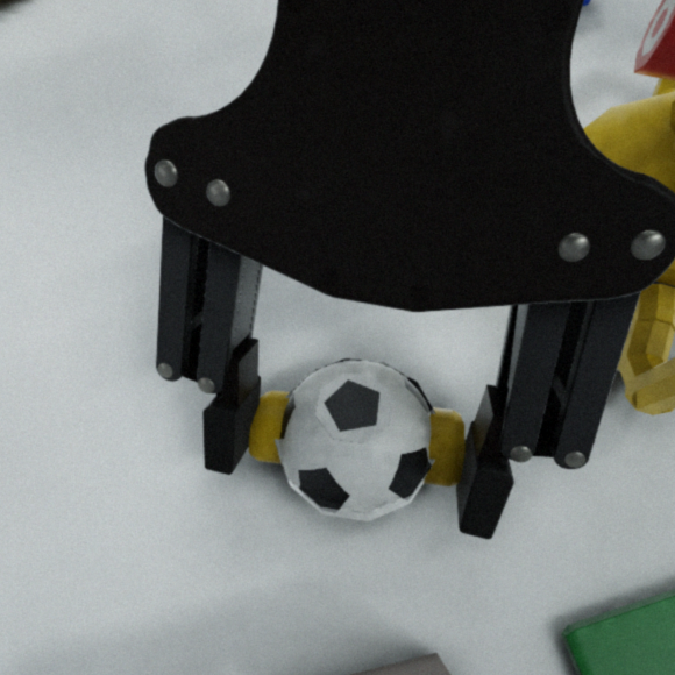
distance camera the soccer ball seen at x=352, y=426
about 4.0 inches
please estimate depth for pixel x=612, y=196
about 2.5 inches
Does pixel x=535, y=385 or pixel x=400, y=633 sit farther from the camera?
pixel x=400, y=633
